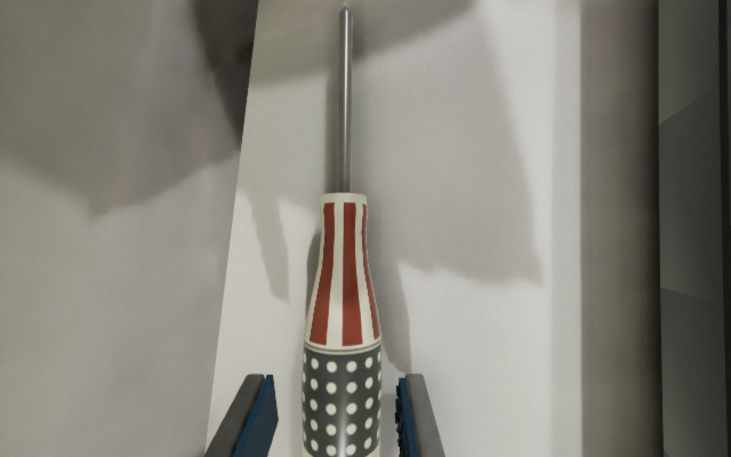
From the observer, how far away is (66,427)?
11.9 centimetres

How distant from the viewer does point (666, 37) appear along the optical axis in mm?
78

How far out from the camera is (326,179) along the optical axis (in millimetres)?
129

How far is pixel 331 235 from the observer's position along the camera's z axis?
10.1cm

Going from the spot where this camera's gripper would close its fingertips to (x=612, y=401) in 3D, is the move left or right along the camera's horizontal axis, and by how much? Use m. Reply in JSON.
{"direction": "right", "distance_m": 0.085}

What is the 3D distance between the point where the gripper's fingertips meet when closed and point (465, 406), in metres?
0.05

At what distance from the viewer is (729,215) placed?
2.28 inches

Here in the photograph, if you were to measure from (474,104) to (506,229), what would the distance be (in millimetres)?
47

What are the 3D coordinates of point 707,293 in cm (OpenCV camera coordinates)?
(7.5, 1.4, 6.2)

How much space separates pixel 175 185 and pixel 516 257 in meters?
0.16

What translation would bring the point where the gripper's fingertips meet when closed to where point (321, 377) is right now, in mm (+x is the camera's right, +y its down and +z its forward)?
(-4, -9, -4)

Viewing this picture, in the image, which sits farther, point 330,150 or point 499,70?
point 330,150

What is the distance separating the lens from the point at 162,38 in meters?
0.14

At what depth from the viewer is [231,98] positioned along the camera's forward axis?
6.81 inches

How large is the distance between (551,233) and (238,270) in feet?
0.46

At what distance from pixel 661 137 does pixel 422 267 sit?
0.260 ft

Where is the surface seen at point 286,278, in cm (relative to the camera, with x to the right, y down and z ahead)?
(-3.8, 2.4, 13.6)

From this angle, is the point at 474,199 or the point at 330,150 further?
the point at 330,150

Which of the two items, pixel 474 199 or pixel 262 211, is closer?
pixel 474 199

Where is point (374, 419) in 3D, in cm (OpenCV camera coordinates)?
(0.3, 6.5, 9.7)

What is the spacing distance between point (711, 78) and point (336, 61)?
4.73 inches

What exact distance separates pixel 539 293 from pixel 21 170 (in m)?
0.18

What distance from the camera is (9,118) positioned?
0.10m

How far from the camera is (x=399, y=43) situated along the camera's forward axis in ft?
0.39

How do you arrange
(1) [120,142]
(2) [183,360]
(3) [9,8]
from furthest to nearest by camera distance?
(2) [183,360] → (1) [120,142] → (3) [9,8]

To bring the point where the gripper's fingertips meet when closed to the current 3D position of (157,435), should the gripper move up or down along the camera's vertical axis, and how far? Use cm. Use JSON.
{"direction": "down", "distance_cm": 5.4}

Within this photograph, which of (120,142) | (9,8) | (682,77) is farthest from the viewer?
(120,142)
